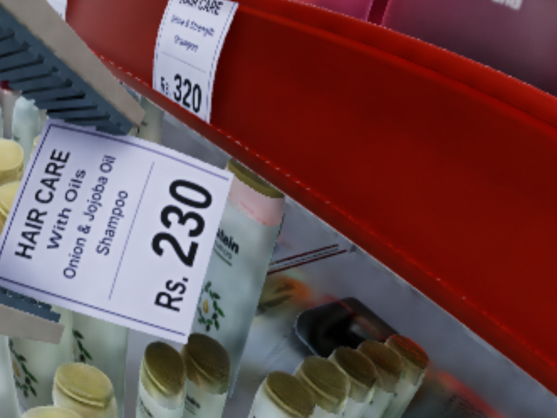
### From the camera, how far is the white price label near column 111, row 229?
~0.100m

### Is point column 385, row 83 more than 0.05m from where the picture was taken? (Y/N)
Y

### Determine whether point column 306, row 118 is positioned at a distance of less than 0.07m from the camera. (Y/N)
N

